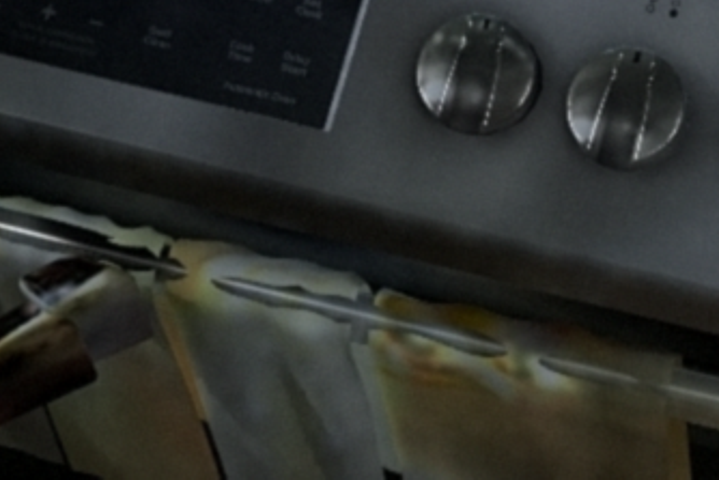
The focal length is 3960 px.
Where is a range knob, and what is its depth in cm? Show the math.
Position in the image: (638, 93)
Edges: (600, 53), (655, 165)
Size in pixels = √((655 − 600)² + (165 − 53)²) = 125 px
Physical size ≈ 5.5 cm
Distance = focal length × physical size / size in pixels = 3960 × 5.5 / 125 = 174.2 cm
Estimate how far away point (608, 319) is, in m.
1.916
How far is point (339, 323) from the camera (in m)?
1.854
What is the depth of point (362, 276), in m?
1.952
